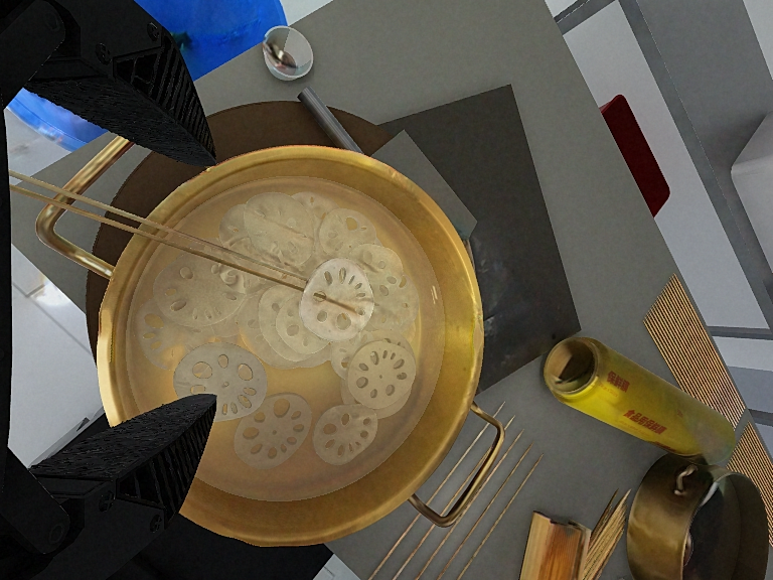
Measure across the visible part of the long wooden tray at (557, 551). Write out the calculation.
Physical size: about 9.5 cm
Edge pixels: (526, 545), (586, 557)
Size in the image = sqrt((586 - 526)^2 + (557 - 545)^2) = 61 px
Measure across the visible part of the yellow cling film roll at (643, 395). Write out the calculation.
Physical size: about 10.3 cm
Edge pixels: (626, 432), (654, 373)
Size in the image = sqrt((654 - 626)^2 + (432 - 373)^2) = 65 px
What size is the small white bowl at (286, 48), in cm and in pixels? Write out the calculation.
Physical size: about 5.7 cm
Edge pixels: (287, 27), (287, 80)
Size in the image = 80 - 27 = 53 px
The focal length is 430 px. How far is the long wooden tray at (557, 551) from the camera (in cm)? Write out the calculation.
Depth = focal length * physical size / size in the image = 430 * 9.5 / 61 = 67.0 cm
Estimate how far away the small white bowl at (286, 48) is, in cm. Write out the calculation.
Depth = focal length * physical size / size in the image = 430 * 5.7 / 53 = 46.2 cm
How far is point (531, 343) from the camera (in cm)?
65.0
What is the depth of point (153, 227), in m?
0.286
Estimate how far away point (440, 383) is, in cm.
44.0
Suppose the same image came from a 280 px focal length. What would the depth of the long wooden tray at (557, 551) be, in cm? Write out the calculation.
Depth = focal length * physical size / size in the image = 280 * 9.5 / 61 = 43.6 cm
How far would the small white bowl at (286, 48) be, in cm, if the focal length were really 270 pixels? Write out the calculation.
Depth = focal length * physical size / size in the image = 270 * 5.7 / 53 = 29.0 cm
